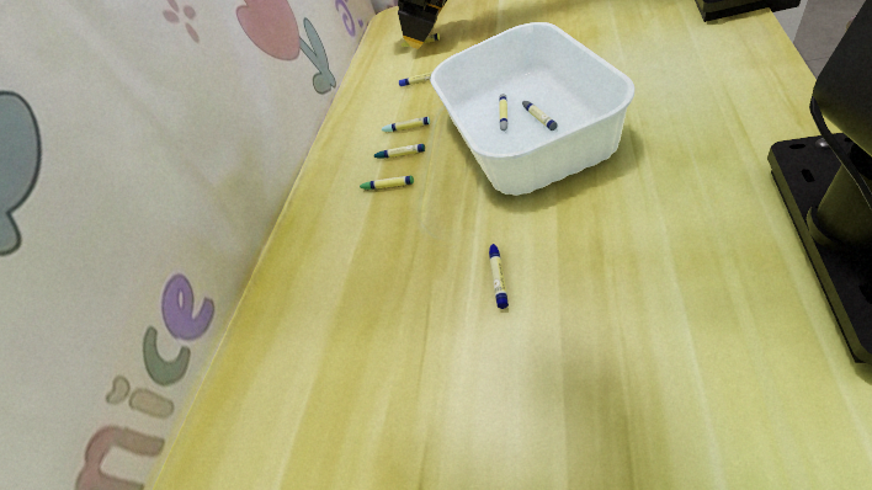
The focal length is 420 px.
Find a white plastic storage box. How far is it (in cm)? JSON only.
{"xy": [532, 62], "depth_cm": 55.8}
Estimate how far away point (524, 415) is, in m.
0.308
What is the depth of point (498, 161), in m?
0.405
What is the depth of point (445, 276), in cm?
41.0
